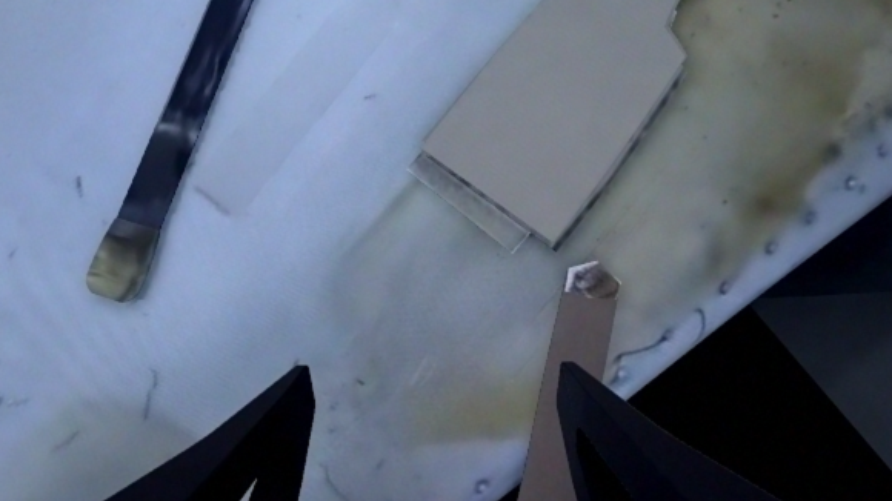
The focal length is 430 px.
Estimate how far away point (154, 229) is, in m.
0.210
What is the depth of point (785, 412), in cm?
63.4
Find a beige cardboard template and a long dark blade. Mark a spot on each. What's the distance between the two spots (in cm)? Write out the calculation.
Beige cardboard template: at (542, 145), depth ≈ 20.7 cm
Long dark blade: at (125, 274), depth ≈ 20.5 cm
Gap in the image plane ≈ 20.7 cm
Depth gap = 20.7 − 20.5 = 0.2 cm
Total distance = √(gap in the image plane² + depth gap²) = √(20.7² + 0.2²) = 20.7 cm
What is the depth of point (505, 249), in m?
0.204
